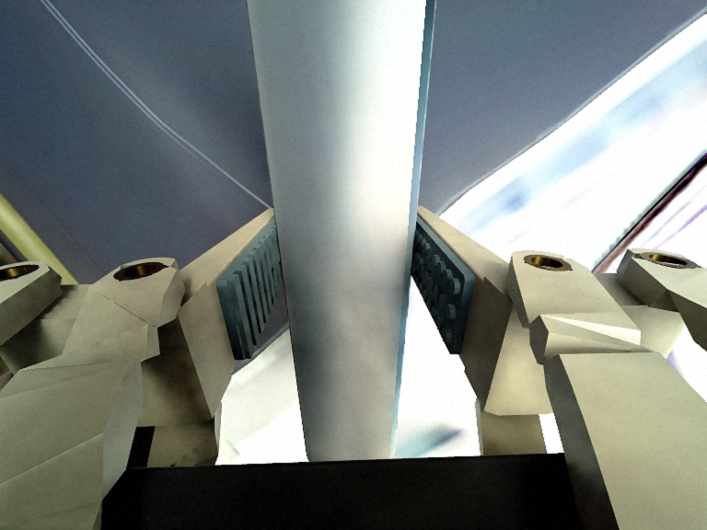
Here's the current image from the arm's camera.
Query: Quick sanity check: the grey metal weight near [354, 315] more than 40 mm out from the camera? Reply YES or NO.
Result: YES
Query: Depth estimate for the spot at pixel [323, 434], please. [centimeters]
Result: 11.6 cm
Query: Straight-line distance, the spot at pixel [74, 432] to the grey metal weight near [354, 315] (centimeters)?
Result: 7.6 cm
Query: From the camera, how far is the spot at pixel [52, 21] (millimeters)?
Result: 189 mm
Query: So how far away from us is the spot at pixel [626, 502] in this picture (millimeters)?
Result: 14 mm
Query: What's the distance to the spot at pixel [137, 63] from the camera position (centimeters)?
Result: 18.7 cm
